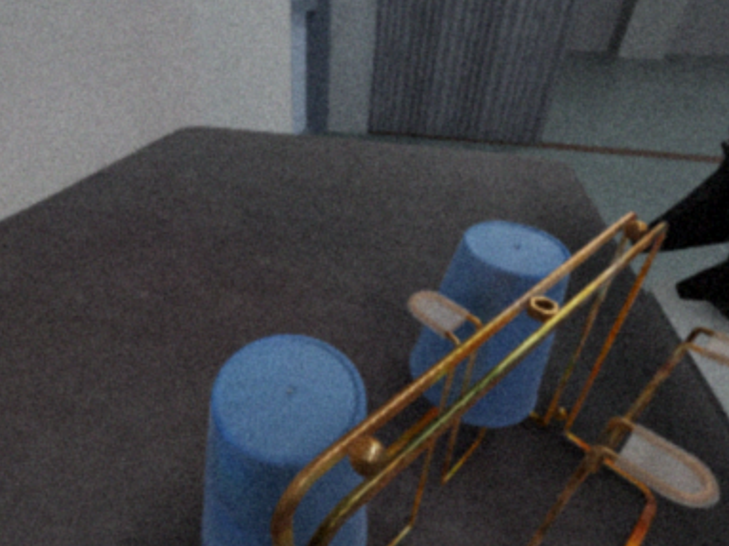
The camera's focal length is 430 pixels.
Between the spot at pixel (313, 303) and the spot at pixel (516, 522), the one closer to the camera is the spot at pixel (516, 522).
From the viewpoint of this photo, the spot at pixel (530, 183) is 71.3 cm away.
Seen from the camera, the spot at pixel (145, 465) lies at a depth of 27.0 cm.
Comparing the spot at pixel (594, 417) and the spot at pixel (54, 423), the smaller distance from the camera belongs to the spot at pixel (54, 423).
